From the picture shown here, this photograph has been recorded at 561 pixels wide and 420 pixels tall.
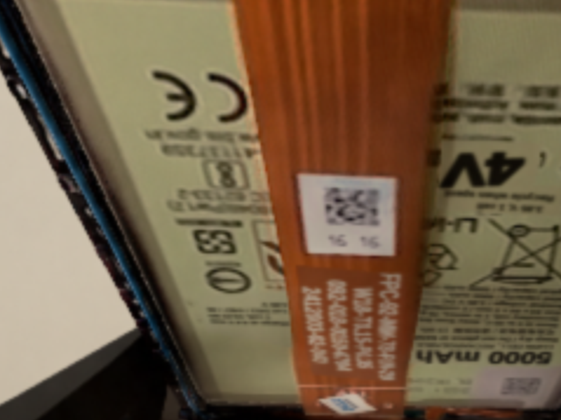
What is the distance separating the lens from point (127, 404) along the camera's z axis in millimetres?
104

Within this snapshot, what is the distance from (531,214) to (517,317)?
0.022 metres

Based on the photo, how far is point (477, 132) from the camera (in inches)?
2.53

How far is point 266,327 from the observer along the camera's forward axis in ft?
0.320

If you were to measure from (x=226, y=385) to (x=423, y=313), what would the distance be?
4.0 centimetres

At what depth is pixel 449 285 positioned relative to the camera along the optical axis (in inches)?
3.33

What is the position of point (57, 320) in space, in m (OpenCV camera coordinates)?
(-0.486, 0.250, 1.604)

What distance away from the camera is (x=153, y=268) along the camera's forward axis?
90 mm

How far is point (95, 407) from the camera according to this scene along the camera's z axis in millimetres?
94

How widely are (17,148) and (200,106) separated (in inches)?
59.99

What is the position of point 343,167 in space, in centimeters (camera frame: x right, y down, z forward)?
(0.7, -0.4, 6.9)

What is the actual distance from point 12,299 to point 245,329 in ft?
5.247

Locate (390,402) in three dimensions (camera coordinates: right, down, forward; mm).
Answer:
(19, 33, 112)

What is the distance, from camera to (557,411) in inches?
4.53

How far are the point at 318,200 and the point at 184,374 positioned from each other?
0.185ft

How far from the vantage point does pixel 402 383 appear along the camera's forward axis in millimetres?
106

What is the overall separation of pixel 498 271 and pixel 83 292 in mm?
1586

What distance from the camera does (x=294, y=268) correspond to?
0.083m
